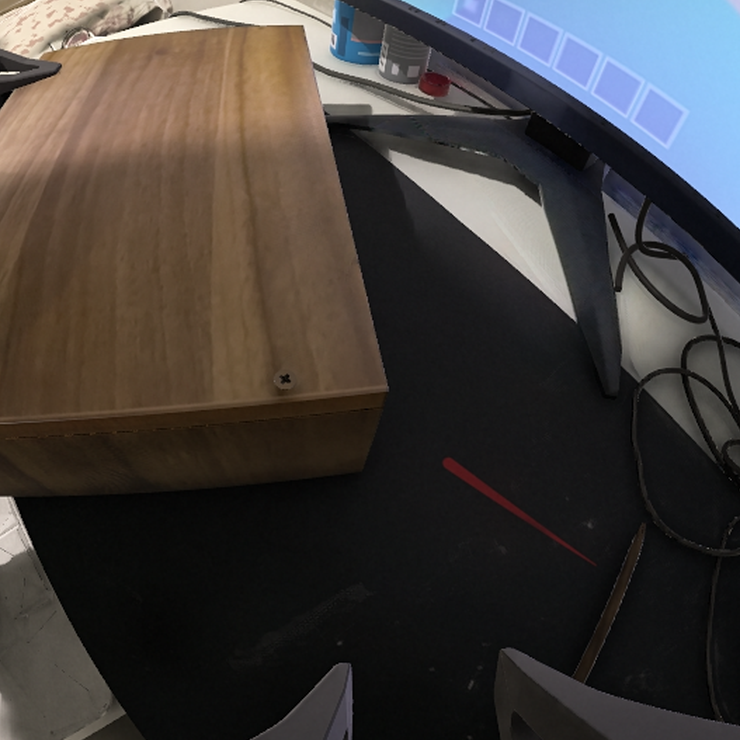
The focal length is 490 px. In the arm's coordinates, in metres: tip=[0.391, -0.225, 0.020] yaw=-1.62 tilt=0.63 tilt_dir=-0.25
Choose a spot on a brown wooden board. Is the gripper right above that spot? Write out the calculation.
Brown wooden board: at (327, 441)
Spot straight below the gripper: (368, 659)
Offset right in the image ≈ -0.020 m
Offset up in the image ≈ 0.080 m
Image right, in the arm's axes = (cos(yaw), sin(yaw)) = (cos(-1.62), sin(-1.62)) = (-0.049, -0.999)
Image up, in the arm's axes = (-sin(yaw), cos(yaw)) = (0.999, -0.049)
Move = offset right * image right + offset up * image up = -0.020 * (-0.049, -0.999) + 0.080 * (0.999, -0.049) = (0.081, 0.016) m
Target = tip + move = (0.391, -0.225) + (0.081, 0.016) = (0.472, -0.209) m
Distance to move = sqrt(0.081^2 + 0.016^2) = 0.083 m
Lined up (within 0.02 m)? 0.083 >= 0.02, so no
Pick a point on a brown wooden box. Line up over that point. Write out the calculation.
Brown wooden box: at (117, 239)
Spot straight below the gripper: (368, 659)
Offset right in the image ≈ -0.110 m
Offset up in the image ≈ 0.141 m
Image right, in the arm's axes = (cos(yaw), sin(yaw)) = (cos(-1.62), sin(-1.62)) = (-0.049, -0.999)
Image up, in the arm's axes = (-sin(yaw), cos(yaw)) = (0.999, -0.049)
Move = offset right * image right + offset up * image up = -0.110 * (-0.049, -0.999) + 0.141 * (0.999, -0.049) = (0.146, 0.103) m
Target = tip + move = (0.391, -0.225) + (0.146, 0.103) = (0.537, -0.122) m
Distance to move = sqrt(0.146^2 + 0.103^2) = 0.179 m
Lined up before moving (within 0.02 m)? 0.179 >= 0.02, so no
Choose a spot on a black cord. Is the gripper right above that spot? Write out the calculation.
Black cord: at (438, 103)
Spot straight below the gripper: (368, 659)
Offset right in the image ≈ 0.053 m
Offset up in the image ≈ 0.389 m
Image right, in the arm's axes = (cos(yaw), sin(yaw)) = (cos(-1.62), sin(-1.62)) = (-0.049, -0.999)
Image up, in the arm's axes = (-sin(yaw), cos(yaw)) = (0.999, -0.049)
Move = offset right * image right + offset up * image up = 0.053 * (-0.049, -0.999) + 0.389 * (0.999, -0.049) = (0.386, -0.072) m
Target = tip + move = (0.391, -0.225) + (0.386, -0.072) = (0.777, -0.297) m
Distance to move = sqrt(0.386^2 + (-0.072)^2) = 0.393 m
Lined up (within 0.02 m)? 0.393 >= 0.02, so no
